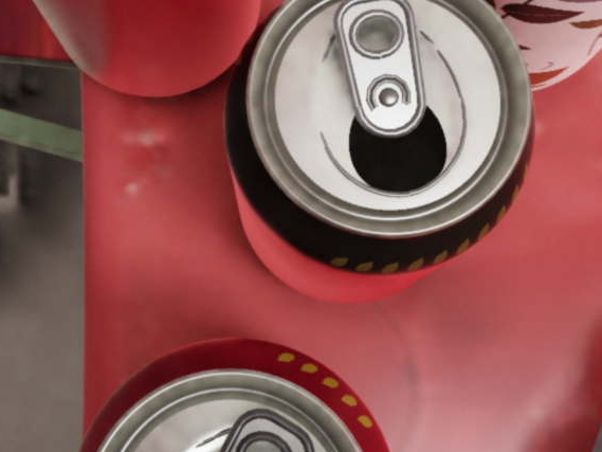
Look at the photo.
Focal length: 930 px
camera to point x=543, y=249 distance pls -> 29.6 cm
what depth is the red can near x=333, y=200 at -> 18.4 cm
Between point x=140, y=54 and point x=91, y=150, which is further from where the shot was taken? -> point x=91, y=150
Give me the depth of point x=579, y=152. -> 30.1 cm
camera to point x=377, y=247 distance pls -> 18.8 cm
